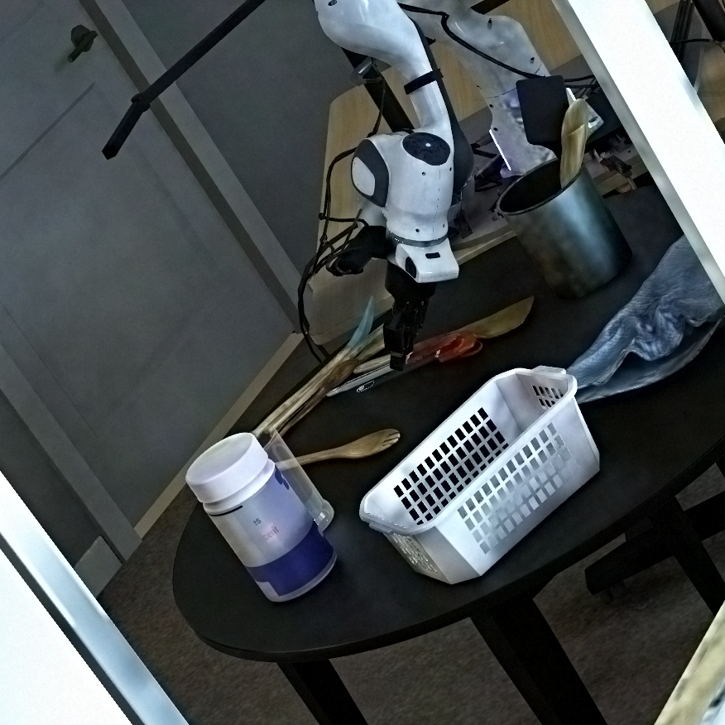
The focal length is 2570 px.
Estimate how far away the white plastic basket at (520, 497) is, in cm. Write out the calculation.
True size ≈ 29.2 cm
Edge pixels: (399, 553), (574, 398)
Size in pixels = √((574 − 399)² + (553 − 398)²) = 234 px
Depth = focal length × true size / size in pixels = 2570 × 29.2 / 234 = 320.7 cm
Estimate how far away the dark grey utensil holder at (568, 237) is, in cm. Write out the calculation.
True size ≈ 20.9 cm
Edge pixels: (532, 168), (595, 290)
Size in pixels = √((595 − 532)² + (290 − 168)²) = 137 px
Depth = focal length × true size / size in pixels = 2570 × 20.9 / 137 = 392.1 cm
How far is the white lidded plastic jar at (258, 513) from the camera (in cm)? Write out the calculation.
True size ≈ 22.8 cm
Edge pixels: (211, 446), (311, 588)
Size in pixels = √((311 − 211)² + (588 − 446)²) = 174 px
Depth = focal length × true size / size in pixels = 2570 × 22.8 / 174 = 336.8 cm
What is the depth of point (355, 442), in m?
3.672
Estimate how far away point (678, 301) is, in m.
3.423
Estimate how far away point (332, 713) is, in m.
3.821
